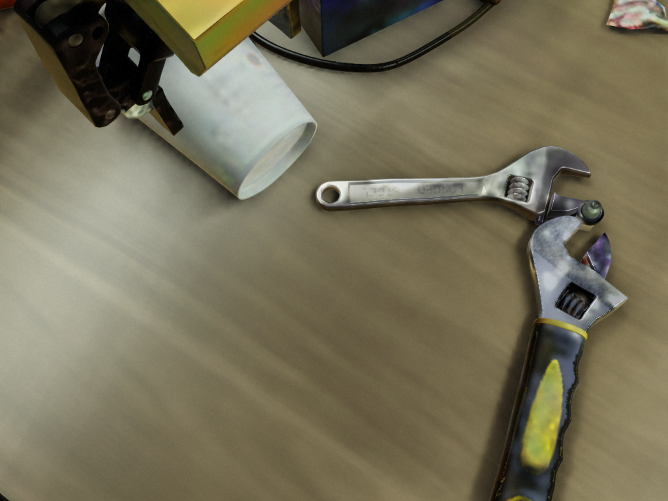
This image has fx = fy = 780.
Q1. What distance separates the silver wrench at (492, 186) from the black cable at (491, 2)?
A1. 0.127 metres.

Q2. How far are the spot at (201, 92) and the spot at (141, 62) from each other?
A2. 0.065 metres.

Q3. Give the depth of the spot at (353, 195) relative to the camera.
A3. 0.438 metres.

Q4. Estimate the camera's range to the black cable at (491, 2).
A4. 0.483 metres.

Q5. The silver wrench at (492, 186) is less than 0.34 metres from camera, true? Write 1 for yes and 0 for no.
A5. 0

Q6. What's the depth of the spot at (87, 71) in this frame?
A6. 0.304 metres.

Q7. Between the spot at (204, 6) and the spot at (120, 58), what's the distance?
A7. 0.157 metres.

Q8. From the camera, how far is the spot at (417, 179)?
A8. 0.439 metres.

